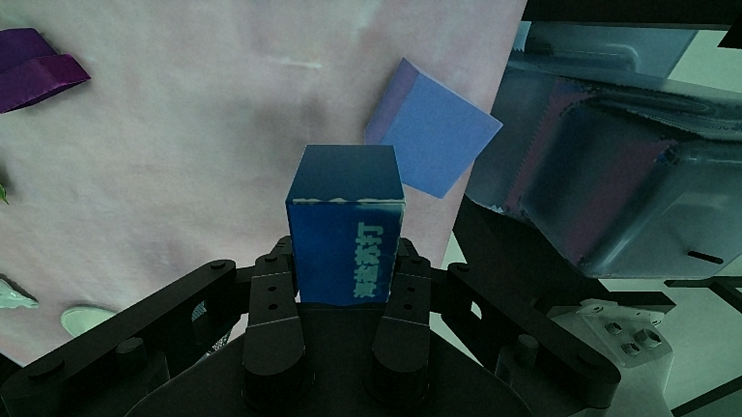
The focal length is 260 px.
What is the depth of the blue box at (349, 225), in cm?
10.2
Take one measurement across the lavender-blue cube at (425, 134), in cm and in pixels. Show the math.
Physical size ≈ 8.9 cm
Endpoints: (378, 103), (470, 164)
Size in pixels = √((470 - 378)² + (164 - 103)²) = 110 px
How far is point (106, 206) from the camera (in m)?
0.282
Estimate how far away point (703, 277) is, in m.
0.359
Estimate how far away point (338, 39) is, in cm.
20.4
